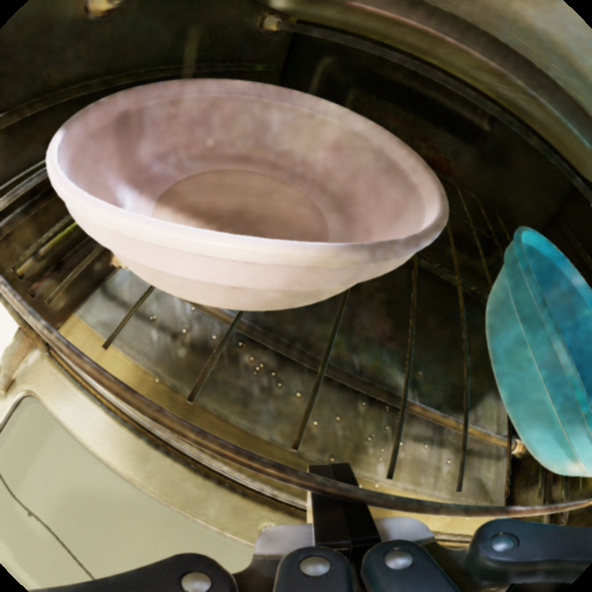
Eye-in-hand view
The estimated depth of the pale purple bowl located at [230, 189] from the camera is 10.4 centimetres.
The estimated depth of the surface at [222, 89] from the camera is 9.7 centimetres.
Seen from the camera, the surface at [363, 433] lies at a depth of 13.6 centimetres.
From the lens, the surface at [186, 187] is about 9.8 centimetres away.
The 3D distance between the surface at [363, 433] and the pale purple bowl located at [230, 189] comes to 13.9 centimetres.
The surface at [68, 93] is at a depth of 6.0 centimetres.
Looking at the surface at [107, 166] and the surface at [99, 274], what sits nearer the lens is the surface at [107, 166].
